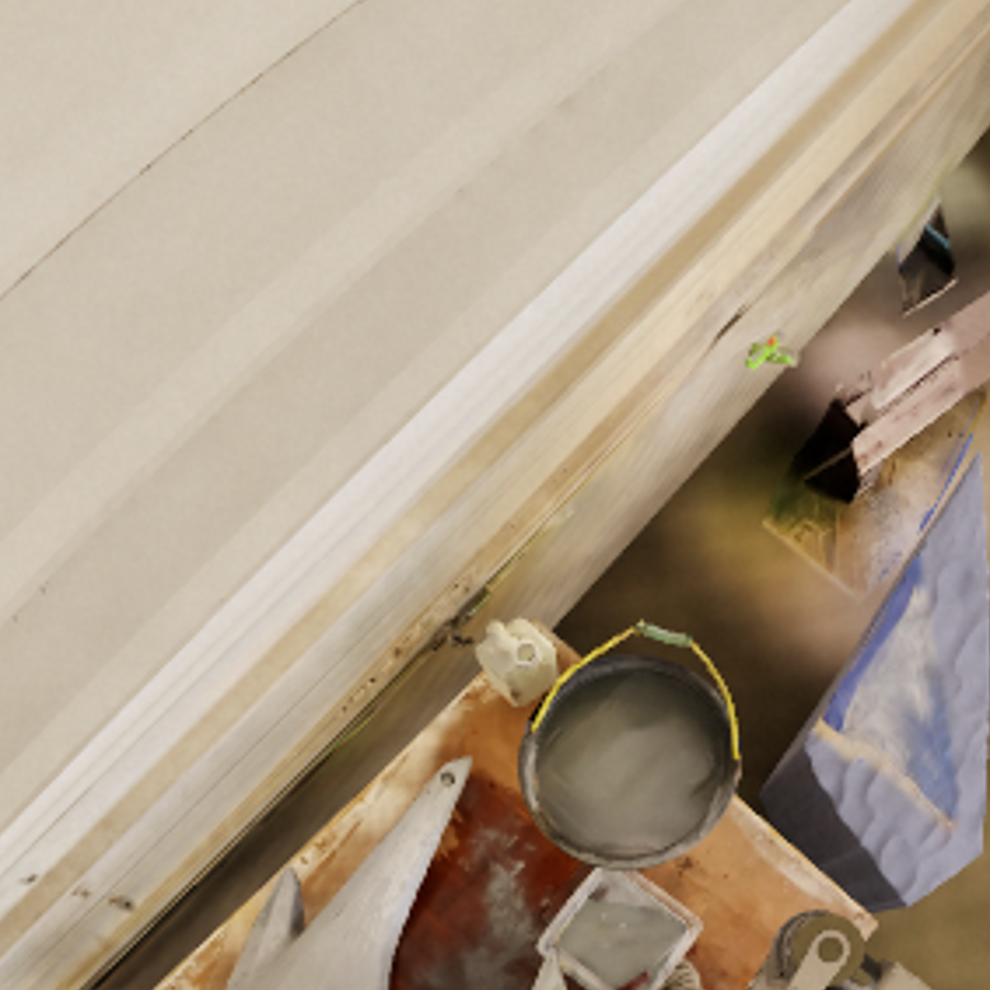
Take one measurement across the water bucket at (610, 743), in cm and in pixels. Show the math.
Actual size ≈ 28.3 cm
Edges: (573, 668), (692, 845)
Apparent size = √((692 - 573)² + (845 - 668)²) = 213 px
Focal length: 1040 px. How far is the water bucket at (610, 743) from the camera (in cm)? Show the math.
Depth = focal length · actual size / apparent size = 1040 · 28.3 / 213 = 138.2 cm
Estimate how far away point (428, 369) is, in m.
1.158
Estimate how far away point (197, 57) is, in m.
0.649
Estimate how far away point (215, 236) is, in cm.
79.2
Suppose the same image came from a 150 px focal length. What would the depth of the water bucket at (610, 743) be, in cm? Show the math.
Depth = focal length · actual size / apparent size = 150 · 28.3 / 213 = 19.9 cm
